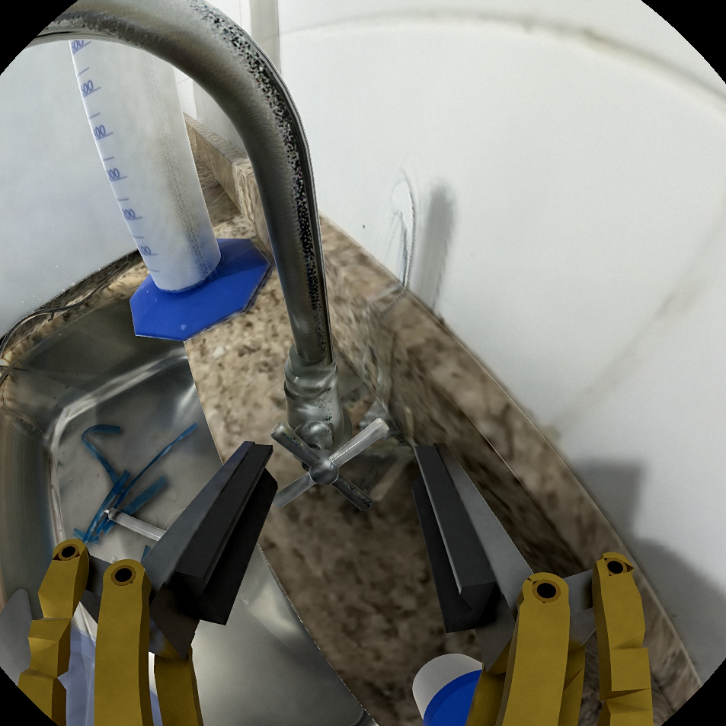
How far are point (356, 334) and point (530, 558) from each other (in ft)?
0.512

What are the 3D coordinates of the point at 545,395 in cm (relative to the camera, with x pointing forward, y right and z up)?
(10.9, 7.0, -1.2)

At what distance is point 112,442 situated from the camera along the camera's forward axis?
0.337 meters

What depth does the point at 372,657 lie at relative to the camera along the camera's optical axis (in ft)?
0.383

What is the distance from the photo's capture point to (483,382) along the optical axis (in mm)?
133

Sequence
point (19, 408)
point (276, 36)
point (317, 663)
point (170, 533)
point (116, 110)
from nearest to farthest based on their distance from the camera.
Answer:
point (170, 533)
point (116, 110)
point (276, 36)
point (317, 663)
point (19, 408)

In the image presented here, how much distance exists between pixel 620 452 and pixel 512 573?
0.066m

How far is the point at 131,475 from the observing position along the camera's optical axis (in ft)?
1.037

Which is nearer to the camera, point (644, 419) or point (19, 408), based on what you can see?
point (644, 419)

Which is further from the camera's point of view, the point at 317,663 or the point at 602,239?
the point at 317,663

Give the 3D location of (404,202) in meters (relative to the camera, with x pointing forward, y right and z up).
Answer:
(0.134, 0.019, 0.074)

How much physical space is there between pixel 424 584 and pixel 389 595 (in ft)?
0.065

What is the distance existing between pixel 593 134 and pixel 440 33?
0.211ft

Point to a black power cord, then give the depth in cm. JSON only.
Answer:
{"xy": [47, 311], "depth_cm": 23.6}

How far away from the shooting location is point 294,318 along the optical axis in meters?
0.111

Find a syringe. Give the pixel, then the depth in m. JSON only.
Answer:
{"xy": [131, 520], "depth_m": 0.267}

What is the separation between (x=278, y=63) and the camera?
157 millimetres

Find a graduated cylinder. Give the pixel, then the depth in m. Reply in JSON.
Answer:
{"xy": [174, 235], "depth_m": 0.203}

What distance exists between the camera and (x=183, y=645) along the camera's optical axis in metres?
0.045

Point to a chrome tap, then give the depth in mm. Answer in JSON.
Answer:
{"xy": [244, 75], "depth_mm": 44}

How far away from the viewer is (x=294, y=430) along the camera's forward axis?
15.7 cm
